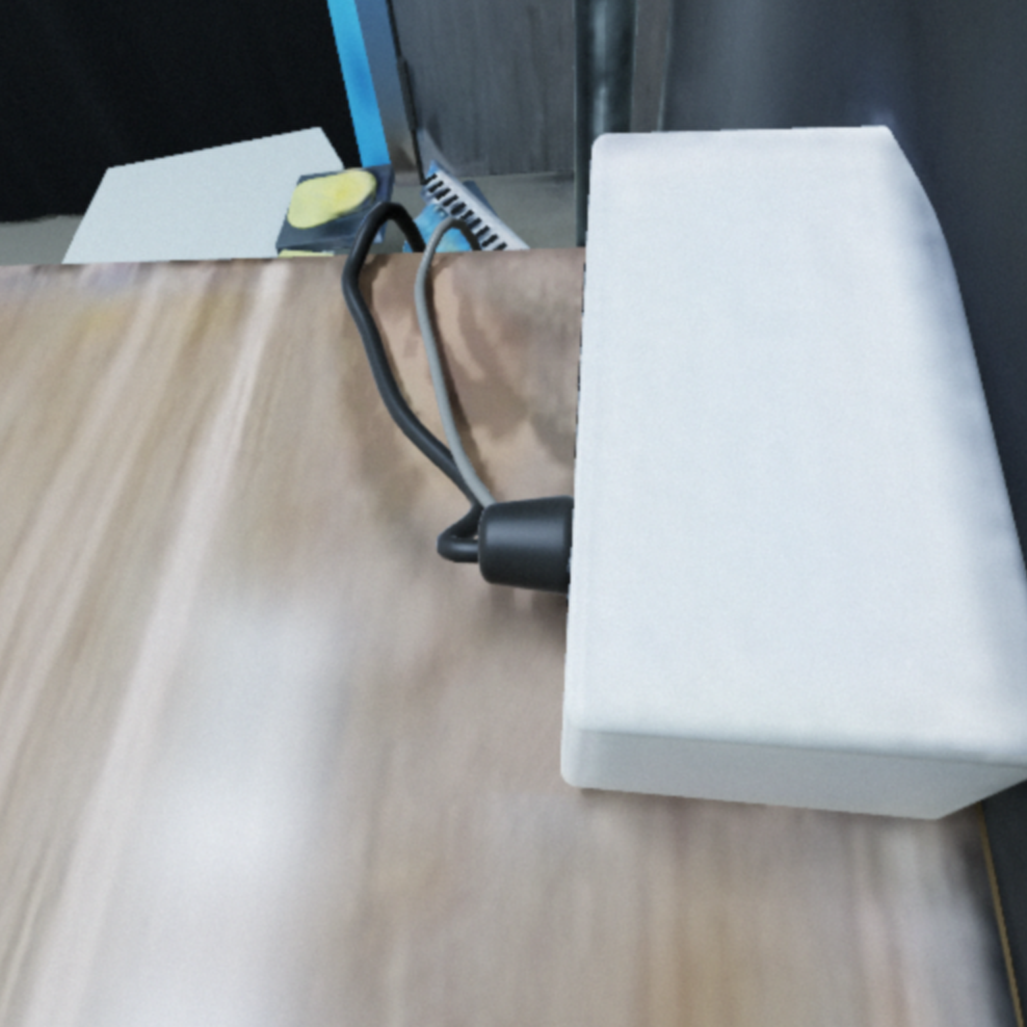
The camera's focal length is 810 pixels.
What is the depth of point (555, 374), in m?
0.215
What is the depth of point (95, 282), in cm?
25.9
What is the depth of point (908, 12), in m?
0.158
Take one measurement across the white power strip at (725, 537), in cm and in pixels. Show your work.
Real size ≈ 14.6 cm
Edges: (604, 134), (807, 809)
Size in pixels = sqrt((807 - 604)^2 + (809 - 134)^2) = 705 px
